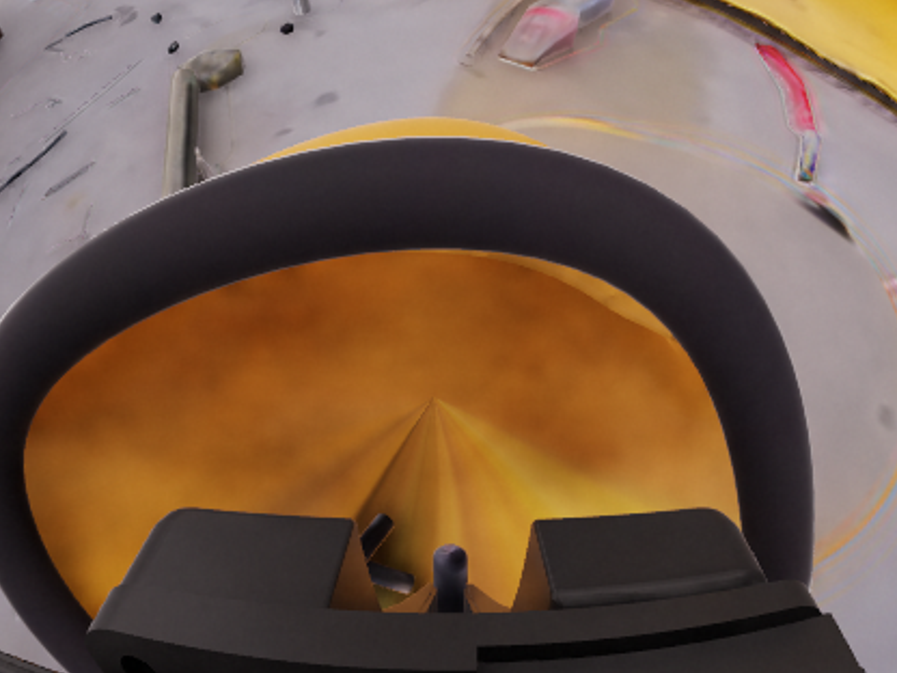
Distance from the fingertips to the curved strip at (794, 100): 37.8 cm.
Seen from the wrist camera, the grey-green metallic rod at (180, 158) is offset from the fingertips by 14.7 cm left.
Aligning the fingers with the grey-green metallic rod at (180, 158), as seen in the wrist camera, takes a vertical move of 10.5 cm up.
